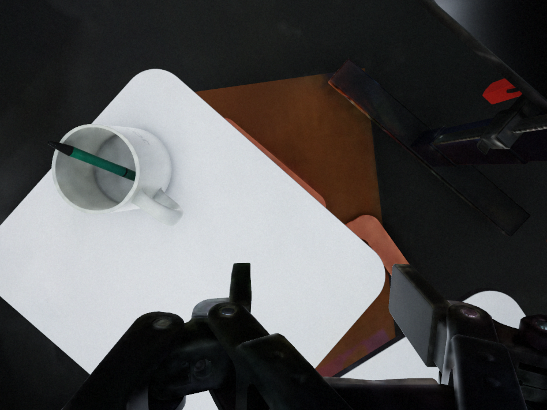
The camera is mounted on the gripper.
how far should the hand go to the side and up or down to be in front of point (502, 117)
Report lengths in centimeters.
right: 23.5cm / up: 5.8cm
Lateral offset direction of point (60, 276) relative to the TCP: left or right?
left
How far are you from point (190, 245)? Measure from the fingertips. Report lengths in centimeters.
34.2cm
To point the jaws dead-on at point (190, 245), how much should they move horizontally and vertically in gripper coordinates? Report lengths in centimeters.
left: 10.0cm / down: 9.9cm
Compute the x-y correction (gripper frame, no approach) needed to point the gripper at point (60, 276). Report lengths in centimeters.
left: 26.3cm / down: 14.1cm
